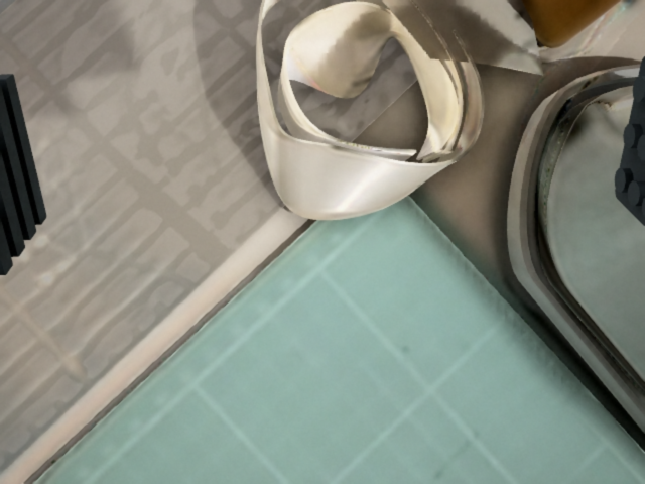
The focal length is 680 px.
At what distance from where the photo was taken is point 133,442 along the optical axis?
200 millimetres

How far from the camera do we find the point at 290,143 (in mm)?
182

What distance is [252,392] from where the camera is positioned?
0.666ft

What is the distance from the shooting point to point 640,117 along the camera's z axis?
0.085 meters

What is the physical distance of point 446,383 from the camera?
0.683 ft

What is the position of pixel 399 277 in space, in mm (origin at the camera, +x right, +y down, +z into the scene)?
(23, 11, 207)

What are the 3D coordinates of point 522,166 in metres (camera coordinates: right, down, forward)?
(0.059, -0.022, 0.201)

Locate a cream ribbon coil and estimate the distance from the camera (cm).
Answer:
[337, 65], 19.7 cm

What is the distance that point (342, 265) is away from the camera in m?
0.206

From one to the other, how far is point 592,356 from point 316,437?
0.278ft

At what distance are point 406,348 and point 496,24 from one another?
98mm

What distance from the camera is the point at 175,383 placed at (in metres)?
0.201

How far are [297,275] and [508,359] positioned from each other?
0.228 ft

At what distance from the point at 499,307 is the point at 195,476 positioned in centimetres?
10.4

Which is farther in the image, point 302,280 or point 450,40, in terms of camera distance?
point 302,280

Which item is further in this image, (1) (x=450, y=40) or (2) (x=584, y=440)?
(2) (x=584, y=440)

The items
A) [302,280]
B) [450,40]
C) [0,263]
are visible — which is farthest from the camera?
[302,280]

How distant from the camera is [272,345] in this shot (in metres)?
0.204
